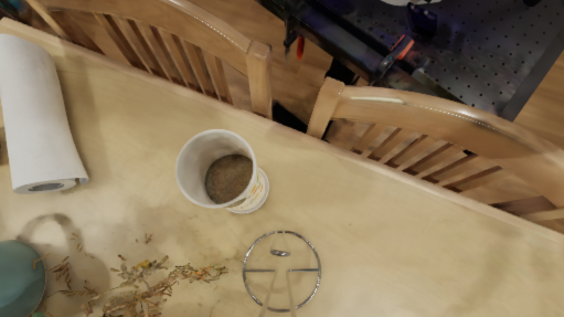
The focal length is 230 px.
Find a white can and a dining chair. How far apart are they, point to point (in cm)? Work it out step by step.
White can: at (211, 161), depth: about 33.8 cm
Dining chair: at (467, 126), depth: about 34.7 cm
Gap in the image plane: about 38.4 cm
Depth gap = 34.7 - 33.8 = 0.9 cm
Total distance = sqrt(gap in the image plane^2 + depth gap^2) = sqrt(38.4^2 + 0.9^2) = 38.4 cm
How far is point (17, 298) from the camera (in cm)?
36.4
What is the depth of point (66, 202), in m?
0.427
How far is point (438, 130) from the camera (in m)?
0.375
